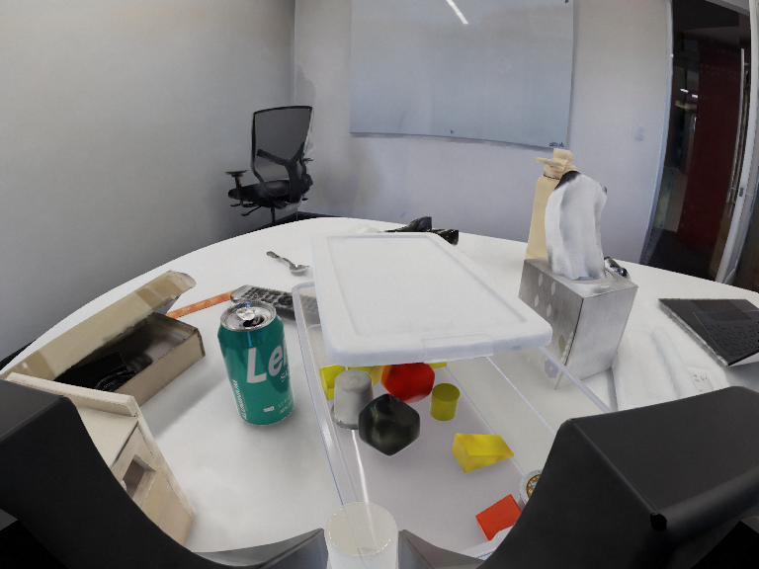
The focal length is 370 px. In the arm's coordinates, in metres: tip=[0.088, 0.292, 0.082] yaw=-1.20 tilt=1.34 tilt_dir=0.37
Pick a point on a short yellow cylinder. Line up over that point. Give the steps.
Short yellow cylinder: pixel (440, 402)
Spot straight below the gripper: below the picture
Gap right in the picture ~ 0.070 m
Gap up in the picture ~ 0.216 m
Picture right, in the arm's axes = (cos(yaw), sin(yaw)) = (cos(-1.20), sin(-1.20)) = (0.362, -0.932)
Picture up, in the arm's axes = (-sin(yaw), cos(yaw)) = (0.932, 0.362)
Move = gap right * picture right + gap up * picture up = 0.070 * (0.362, -0.932) + 0.216 * (0.932, 0.362) = (0.227, 0.013) m
Target = tip + move = (0.088, 0.292) + (0.227, 0.013) = (0.315, 0.305) m
Length of the move = sqrt(0.227**2 + 0.013**2) = 0.227 m
Lined up to begin with (within 0.02 m)? 0.227 >= 0.02, so no
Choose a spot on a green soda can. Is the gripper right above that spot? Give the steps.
Green soda can: pixel (251, 369)
Spot straight below the gripper: below the picture
Gap right in the picture ~ -0.109 m
Gap up in the picture ~ 0.200 m
Picture right, in the arm's axes = (cos(yaw), sin(yaw)) = (cos(-1.20), sin(-1.20)) = (0.362, -0.932)
Picture up, in the arm's axes = (-sin(yaw), cos(yaw)) = (0.932, 0.362)
Move = gap right * picture right + gap up * picture up = -0.109 * (0.362, -0.932) + 0.200 * (0.932, 0.362) = (0.147, 0.174) m
Target = tip + move = (0.088, 0.292) + (0.147, 0.174) = (0.235, 0.466) m
Length of the move = sqrt(0.147**2 + 0.174**2) = 0.228 m
Lined up (within 0.02 m)? 0.228 >= 0.02, so no
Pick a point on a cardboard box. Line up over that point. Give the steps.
Cardboard box: pixel (131, 316)
Spot straight below the gripper: below the picture
Gap right in the picture ~ -0.262 m
Gap up in the picture ~ 0.239 m
Picture right, in the arm's axes = (cos(yaw), sin(yaw)) = (cos(-1.20), sin(-1.20)) = (0.362, -0.932)
Picture up, in the arm's axes = (-sin(yaw), cos(yaw)) = (0.932, 0.362)
Move = gap right * picture right + gap up * picture up = -0.262 * (0.362, -0.932) + 0.239 * (0.932, 0.362) = (0.128, 0.331) m
Target = tip + move = (0.088, 0.292) + (0.128, 0.331) = (0.216, 0.623) m
Length of the move = sqrt(0.128**2 + 0.331**2) = 0.355 m
Lined up to begin with (within 0.02 m)? 0.355 >= 0.02, so no
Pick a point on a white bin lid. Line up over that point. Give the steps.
White bin lid: pixel (405, 276)
Spot straight below the gripper: below the picture
Gap right in the picture ~ 0.037 m
Gap up in the picture ~ 0.328 m
Picture right, in the arm's axes = (cos(yaw), sin(yaw)) = (cos(-1.20), sin(-1.20)) = (0.362, -0.932)
Picture up, in the arm's axes = (-sin(yaw), cos(yaw)) = (0.932, 0.362)
Move = gap right * picture right + gap up * picture up = 0.037 * (0.362, -0.932) + 0.328 * (0.932, 0.362) = (0.319, 0.084) m
Target = tip + move = (0.088, 0.292) + (0.319, 0.084) = (0.407, 0.376) m
Length of the move = sqrt(0.319**2 + 0.084**2) = 0.330 m
Lined up to begin with (within 0.02 m)? 0.330 >= 0.02, so no
